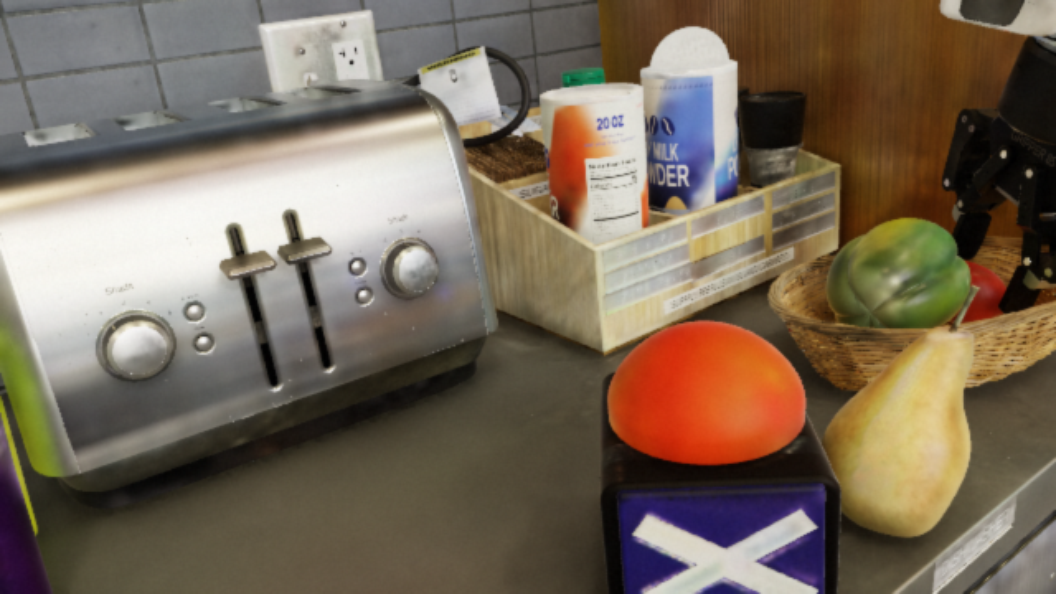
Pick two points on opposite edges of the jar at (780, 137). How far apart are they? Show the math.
Physical span ≈ 5.2 cm
Edges: (742, 141), (803, 136)
Span in pixels = √((803 - 742)² + (141 - 136)²) = 61 px
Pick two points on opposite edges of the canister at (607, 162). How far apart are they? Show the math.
Physical span ≈ 7.5 cm
Edges: (546, 166), (646, 161)
Span in pixels = √((646 - 546)² + (166 - 161)²) = 100 px
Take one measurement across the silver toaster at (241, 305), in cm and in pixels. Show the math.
Physical span ≈ 23.5 cm
Edges: (209, 102), (266, 455)
Span in pixels = √((266 - 209)² + (455 - 102)²) = 358 px
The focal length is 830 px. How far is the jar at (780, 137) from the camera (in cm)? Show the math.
Distance = focal length · physical span / span in pixels = 830 · 5.2 / 61 = 70.8 cm
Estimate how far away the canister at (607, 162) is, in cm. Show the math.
Distance = focal length · physical span / span in pixels = 830 · 7.5 / 100 = 62.2 cm
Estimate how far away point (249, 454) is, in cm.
52.6
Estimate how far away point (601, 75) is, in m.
0.762
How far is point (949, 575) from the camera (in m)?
0.397
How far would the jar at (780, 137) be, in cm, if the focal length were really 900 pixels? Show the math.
Distance = focal length · physical span / span in pixels = 900 · 5.2 / 61 = 76.7 cm
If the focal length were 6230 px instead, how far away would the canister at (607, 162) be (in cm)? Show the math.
Distance = focal length · physical span / span in pixels = 6230 · 7.5 / 100 = 467.2 cm
